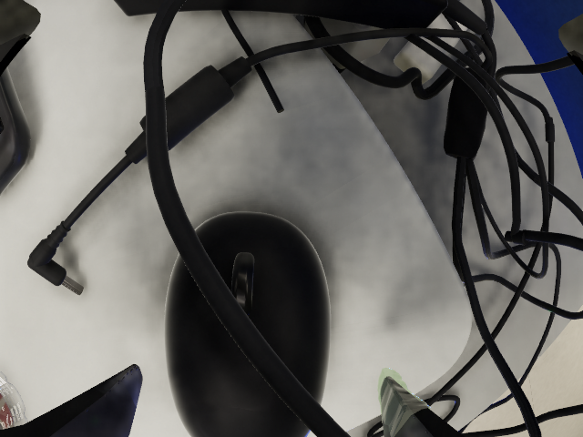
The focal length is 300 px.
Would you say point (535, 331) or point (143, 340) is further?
point (535, 331)

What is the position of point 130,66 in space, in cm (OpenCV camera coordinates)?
(-6.8, -6.4, 10.5)

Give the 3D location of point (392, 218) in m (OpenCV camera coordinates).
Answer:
(0.040, 0.000, 0.116)

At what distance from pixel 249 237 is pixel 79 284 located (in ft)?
0.28

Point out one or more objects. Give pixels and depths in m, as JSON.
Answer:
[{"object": "black power cable", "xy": [209, 85], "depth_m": 0.091}]

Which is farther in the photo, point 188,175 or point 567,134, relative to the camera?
point 567,134

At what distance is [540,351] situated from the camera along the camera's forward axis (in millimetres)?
187

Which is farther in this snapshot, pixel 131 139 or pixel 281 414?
pixel 131 139

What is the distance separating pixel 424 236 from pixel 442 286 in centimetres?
2.5

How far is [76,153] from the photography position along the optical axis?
0.350ft

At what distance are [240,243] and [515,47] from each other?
249 mm

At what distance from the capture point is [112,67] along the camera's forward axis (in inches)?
4.10

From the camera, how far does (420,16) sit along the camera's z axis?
9.1 centimetres

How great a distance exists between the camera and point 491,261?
176mm

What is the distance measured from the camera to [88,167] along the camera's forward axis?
0.353 ft

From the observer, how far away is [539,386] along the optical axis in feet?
3.53

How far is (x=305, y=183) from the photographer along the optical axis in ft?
0.37

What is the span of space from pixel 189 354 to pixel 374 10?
0.14 m
